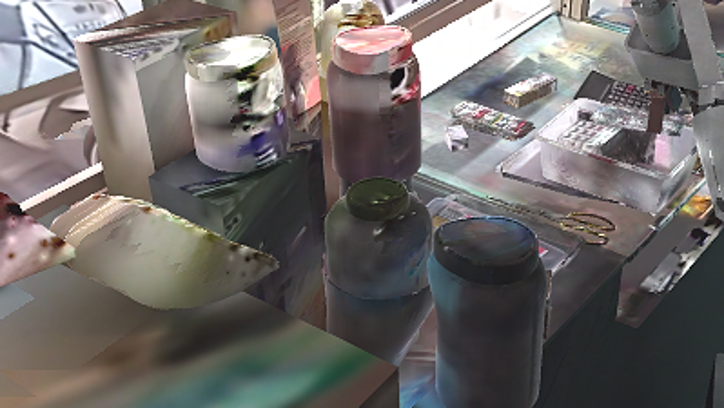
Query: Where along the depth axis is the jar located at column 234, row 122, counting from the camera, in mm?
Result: 978 mm.
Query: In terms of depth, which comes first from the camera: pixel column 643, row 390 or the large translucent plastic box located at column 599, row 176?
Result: The large translucent plastic box located at column 599, row 176.
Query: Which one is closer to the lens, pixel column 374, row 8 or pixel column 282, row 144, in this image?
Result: Pixel column 282, row 144.
